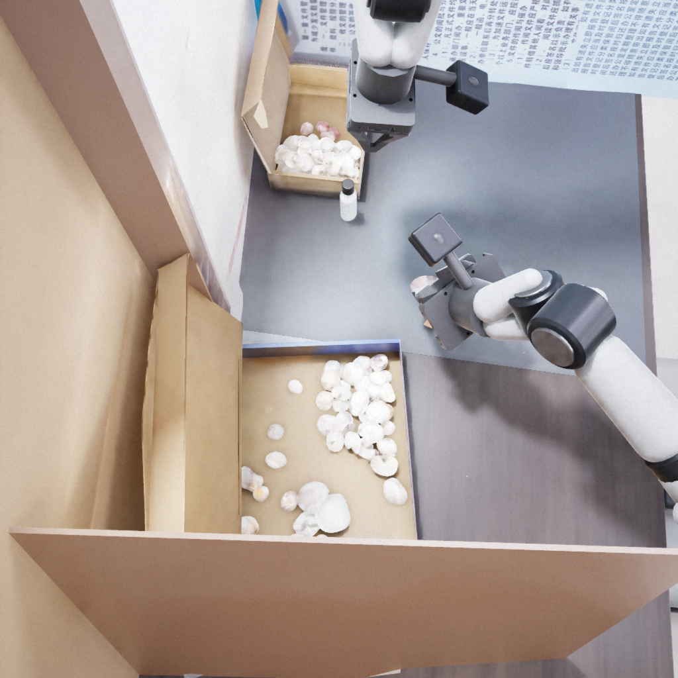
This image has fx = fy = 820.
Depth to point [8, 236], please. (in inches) 20.7 inches.
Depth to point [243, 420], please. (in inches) 39.9 inches.
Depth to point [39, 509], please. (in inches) 23.8 inches.
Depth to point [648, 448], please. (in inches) 30.0 inches.
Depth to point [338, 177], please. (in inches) 42.4 inches.
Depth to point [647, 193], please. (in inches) 76.9 inches.
